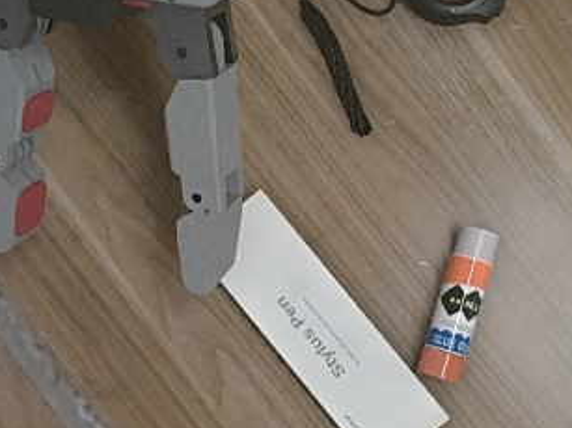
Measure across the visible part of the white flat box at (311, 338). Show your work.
Real span ≈ 5.8 cm
Endpoints: (285, 360), (355, 303)
Apparent span = √((355 - 285)² + (360 - 303)²) = 90 px
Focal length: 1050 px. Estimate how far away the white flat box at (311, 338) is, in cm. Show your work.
Depth = focal length · real span / apparent span = 1050 · 5.8 / 90 = 67.7 cm
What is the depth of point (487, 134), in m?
0.678
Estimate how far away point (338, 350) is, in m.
0.666
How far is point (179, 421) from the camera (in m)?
0.690
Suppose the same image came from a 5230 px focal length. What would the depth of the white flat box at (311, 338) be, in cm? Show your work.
Depth = focal length · real span / apparent span = 5230 · 5.8 / 90 = 337.0 cm
